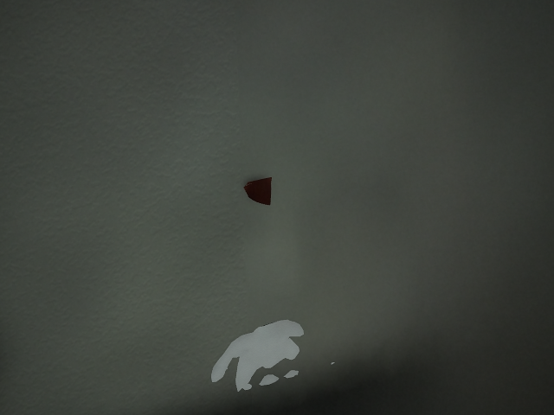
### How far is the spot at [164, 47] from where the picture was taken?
Around 1.81 m.

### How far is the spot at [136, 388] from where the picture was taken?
Around 1.97 m.

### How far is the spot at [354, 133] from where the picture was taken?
Around 1.99 m.

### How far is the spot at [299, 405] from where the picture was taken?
Around 2.11 m.

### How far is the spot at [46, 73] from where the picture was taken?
Around 1.75 m.

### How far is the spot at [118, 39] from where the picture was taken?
Around 1.78 m.

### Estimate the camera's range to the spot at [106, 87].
Around 1.79 m.

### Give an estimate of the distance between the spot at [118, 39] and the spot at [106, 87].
Around 0.06 m.

